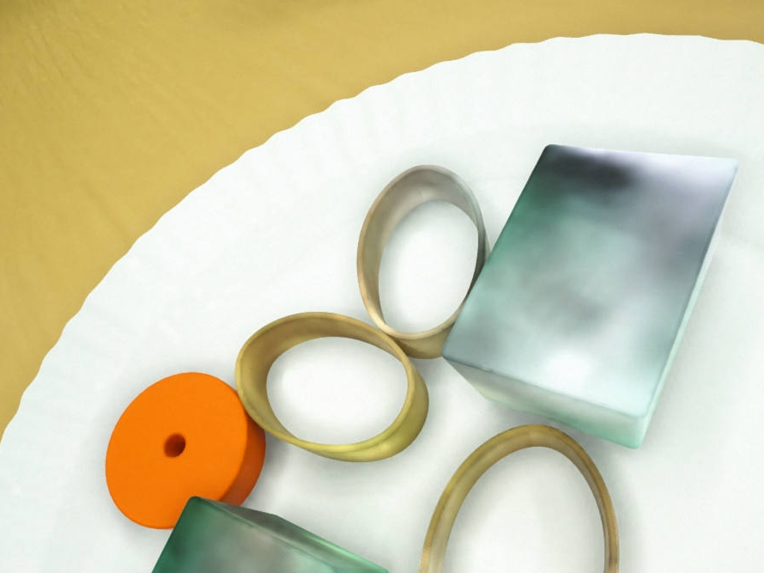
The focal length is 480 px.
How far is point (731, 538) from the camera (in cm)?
7.7
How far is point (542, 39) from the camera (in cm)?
13.8
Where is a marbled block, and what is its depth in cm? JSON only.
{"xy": [620, 249], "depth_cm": 7.2}
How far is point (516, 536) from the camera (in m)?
0.09
